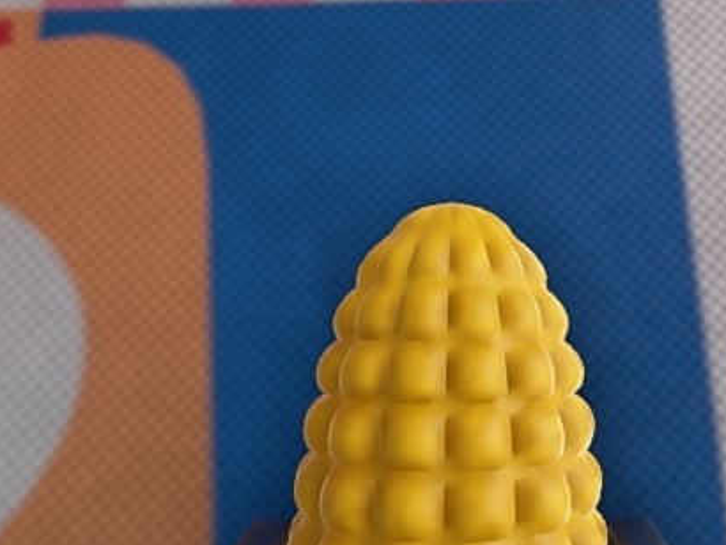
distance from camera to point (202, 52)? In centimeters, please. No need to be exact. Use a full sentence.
Measured from the camera, point (202, 52) is 11 centimeters away.
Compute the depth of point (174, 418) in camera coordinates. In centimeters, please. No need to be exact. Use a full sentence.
The z-distance from the camera to point (174, 418) is 10 centimeters.
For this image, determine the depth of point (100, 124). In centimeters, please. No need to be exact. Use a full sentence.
From the lens, point (100, 124) is about 11 centimeters away.
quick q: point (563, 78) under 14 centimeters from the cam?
Yes.
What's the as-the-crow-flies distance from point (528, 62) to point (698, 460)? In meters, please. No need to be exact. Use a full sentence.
The actual distance between point (528, 62) and point (698, 460) is close to 0.06 meters.
